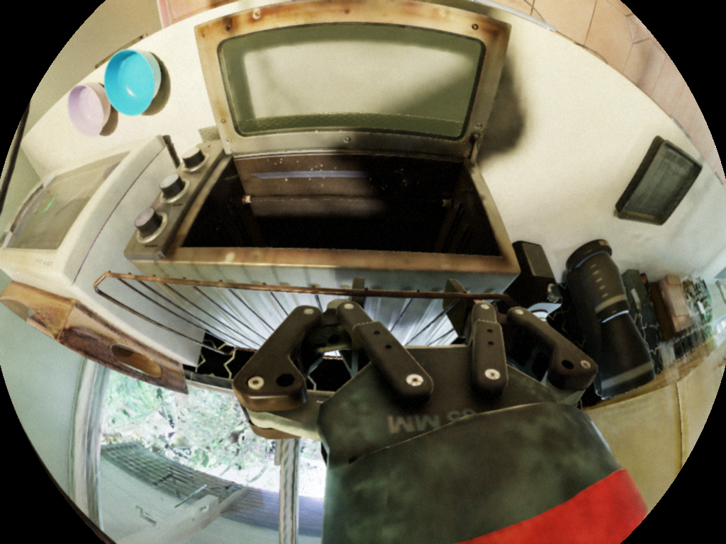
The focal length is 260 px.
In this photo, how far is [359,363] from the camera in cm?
9.9

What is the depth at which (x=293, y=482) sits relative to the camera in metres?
0.465

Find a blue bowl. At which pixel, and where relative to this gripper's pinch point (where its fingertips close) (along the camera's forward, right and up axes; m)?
(135, 89), offset (0.055, -0.400, 0.311)

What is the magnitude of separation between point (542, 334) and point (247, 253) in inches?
8.75

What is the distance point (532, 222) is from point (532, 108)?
0.932ft

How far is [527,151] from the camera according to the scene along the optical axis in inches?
13.79

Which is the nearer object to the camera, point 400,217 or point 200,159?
point 200,159

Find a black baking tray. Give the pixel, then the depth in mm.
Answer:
[637, 203], 377 mm

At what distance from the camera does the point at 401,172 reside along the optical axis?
0.334 meters

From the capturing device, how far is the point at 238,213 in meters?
0.346

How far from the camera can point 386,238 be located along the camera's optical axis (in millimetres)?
463

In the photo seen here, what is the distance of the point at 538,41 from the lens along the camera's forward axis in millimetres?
189

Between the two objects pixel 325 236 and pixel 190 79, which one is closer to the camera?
pixel 190 79

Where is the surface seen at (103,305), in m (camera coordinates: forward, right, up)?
(0.220, -0.351, -0.045)

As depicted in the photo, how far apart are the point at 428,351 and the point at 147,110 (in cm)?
53.0

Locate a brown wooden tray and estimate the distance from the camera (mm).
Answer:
(162, 372), 376 mm

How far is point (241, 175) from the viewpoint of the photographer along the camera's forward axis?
335mm

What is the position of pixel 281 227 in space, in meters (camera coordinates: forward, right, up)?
(0.443, -0.146, 0.079)

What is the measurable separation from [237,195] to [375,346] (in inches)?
13.70

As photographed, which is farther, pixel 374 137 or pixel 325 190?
pixel 325 190
